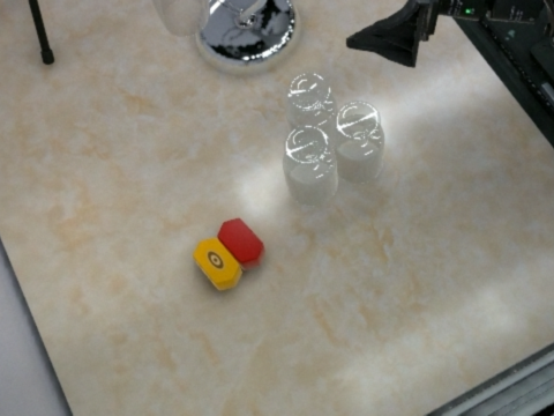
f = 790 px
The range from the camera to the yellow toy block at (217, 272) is 38.6 inches.
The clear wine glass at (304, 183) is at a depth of 38.3 inches.
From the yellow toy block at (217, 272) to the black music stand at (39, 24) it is 17.9 inches.
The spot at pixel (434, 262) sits 39.0 inches from the camera.
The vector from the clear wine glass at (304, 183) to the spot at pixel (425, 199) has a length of 6.6 inches.
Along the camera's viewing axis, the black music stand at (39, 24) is 44.3 inches out.
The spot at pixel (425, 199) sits 40.4 inches from the camera.
